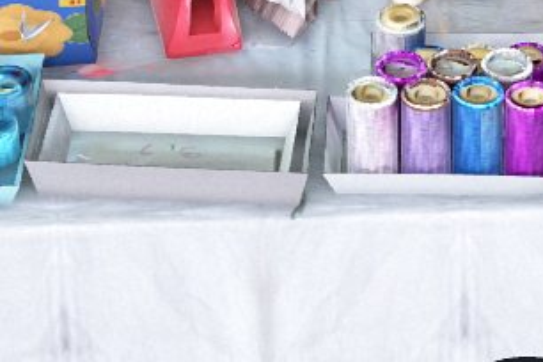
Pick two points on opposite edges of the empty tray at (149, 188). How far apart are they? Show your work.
Real span ≈ 29.0 cm
Edges: (30, 136), (310, 148)
Apparent span = √((310 - 30)² + (148 - 136)²) = 280 px
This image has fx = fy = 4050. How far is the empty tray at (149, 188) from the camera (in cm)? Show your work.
Depth = focal length · real span / apparent span = 4050 · 29.0 / 280 = 419.5 cm
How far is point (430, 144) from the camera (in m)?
4.16
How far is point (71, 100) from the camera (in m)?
4.24
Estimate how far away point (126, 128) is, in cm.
425.0
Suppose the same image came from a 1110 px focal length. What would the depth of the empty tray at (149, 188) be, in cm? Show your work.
Depth = focal length · real span / apparent span = 1110 · 29.0 / 280 = 115.0 cm
